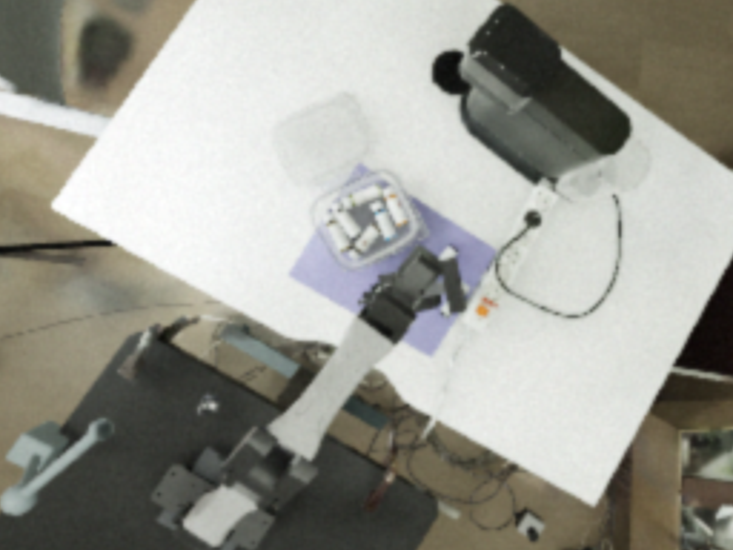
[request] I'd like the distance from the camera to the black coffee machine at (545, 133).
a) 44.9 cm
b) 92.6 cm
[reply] b) 92.6 cm
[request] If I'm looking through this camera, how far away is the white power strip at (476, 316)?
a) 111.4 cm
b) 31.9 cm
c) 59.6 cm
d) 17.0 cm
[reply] a) 111.4 cm
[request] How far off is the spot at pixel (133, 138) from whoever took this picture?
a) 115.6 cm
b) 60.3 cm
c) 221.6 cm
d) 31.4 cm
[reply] a) 115.6 cm
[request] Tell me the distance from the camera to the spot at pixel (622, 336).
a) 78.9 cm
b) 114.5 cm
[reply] b) 114.5 cm
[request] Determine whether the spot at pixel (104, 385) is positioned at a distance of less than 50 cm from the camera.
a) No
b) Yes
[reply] a) No
